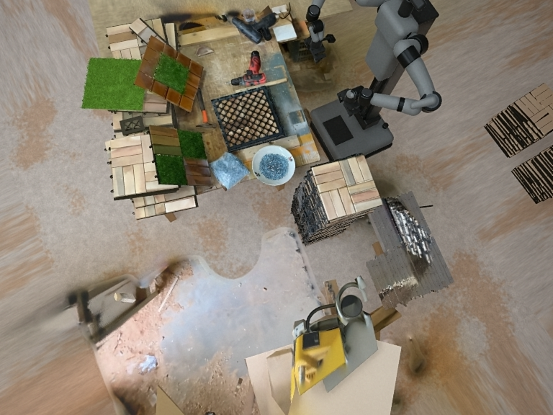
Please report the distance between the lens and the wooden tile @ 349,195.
199cm
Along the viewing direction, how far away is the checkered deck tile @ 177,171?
188cm
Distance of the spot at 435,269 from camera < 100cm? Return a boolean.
false
